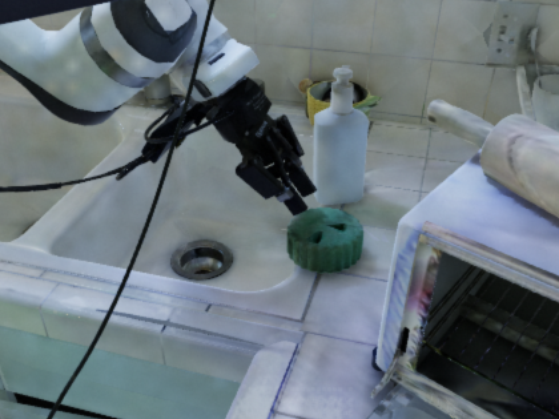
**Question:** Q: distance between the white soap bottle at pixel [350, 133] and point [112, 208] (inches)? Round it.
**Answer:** I'd say 17 inches.

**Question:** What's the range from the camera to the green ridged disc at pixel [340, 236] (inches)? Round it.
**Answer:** 29 inches from the camera.

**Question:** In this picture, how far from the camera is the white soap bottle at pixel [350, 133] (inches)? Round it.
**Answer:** I'd say 32 inches.

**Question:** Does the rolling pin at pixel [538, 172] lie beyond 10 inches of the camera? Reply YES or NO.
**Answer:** YES

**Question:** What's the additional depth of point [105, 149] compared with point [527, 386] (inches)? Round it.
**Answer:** by 25 inches

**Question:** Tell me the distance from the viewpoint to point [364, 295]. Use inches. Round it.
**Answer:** Somewhere near 28 inches.

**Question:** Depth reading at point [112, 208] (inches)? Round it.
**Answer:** Somewhere near 39 inches.

